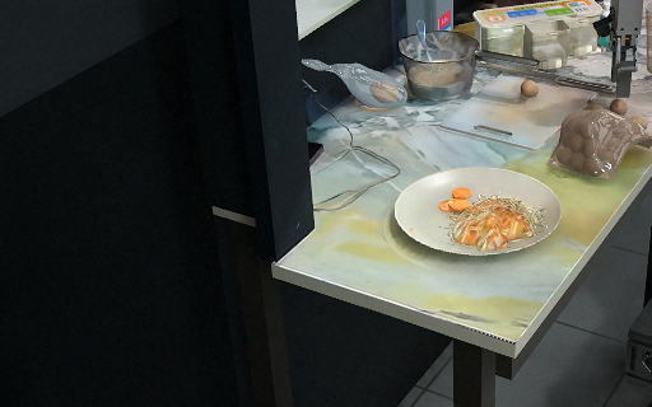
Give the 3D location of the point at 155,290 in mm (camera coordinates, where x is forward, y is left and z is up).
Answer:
(1782, 271, -139)

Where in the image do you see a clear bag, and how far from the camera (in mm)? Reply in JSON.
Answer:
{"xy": [367, 90], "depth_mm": 2012}

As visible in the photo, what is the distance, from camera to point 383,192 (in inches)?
72.44

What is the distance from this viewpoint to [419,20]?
2165mm

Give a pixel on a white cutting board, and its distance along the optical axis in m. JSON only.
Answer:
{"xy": [502, 117], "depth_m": 2.026}

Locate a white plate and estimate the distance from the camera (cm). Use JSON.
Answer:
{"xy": [484, 181], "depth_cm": 182.9}

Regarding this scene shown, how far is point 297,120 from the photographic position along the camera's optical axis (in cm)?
164.0

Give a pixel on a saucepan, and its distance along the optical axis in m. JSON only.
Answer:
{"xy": [431, 85], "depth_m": 2.086}

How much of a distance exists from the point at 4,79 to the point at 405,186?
0.704 m

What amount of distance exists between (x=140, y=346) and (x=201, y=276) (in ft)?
0.551

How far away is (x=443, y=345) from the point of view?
9.470 ft

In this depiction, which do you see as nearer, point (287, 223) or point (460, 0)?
point (287, 223)

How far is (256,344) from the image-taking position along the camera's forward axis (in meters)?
2.018

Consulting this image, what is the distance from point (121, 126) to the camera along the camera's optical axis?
1620mm

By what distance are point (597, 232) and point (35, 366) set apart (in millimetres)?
855

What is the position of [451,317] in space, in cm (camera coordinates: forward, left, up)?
(154.1, -17.3, -15.7)

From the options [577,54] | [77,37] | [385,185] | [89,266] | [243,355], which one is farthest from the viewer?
[577,54]

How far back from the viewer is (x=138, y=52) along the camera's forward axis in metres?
1.612

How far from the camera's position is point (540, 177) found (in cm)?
184.8

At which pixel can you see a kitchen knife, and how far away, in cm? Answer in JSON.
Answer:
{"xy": [574, 83], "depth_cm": 210.2}

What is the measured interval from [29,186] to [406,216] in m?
0.582
